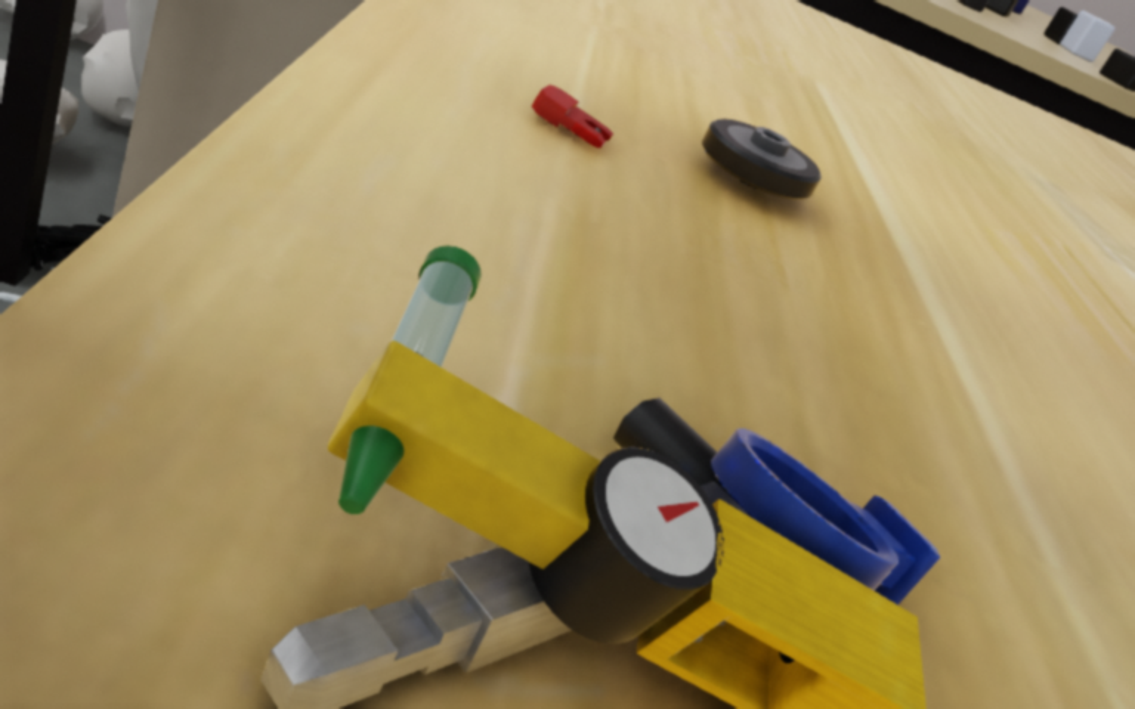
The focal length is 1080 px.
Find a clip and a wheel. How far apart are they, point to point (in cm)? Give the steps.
Clip: pixel (565, 108), depth ≈ 38.3 cm
Wheel: pixel (750, 163), depth ≈ 39.9 cm
Offset in the image plane ≈ 7.0 cm
Depth offset = 39.9 - 38.3 = 1.6 cm
Straight-line distance = sqrt(offset in the image plane^2 + depth offset^2) = sqrt(7.0^2 + 1.6^2) = 7.2 cm
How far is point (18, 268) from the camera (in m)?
1.397
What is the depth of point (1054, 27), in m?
1.386
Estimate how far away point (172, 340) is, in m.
0.201
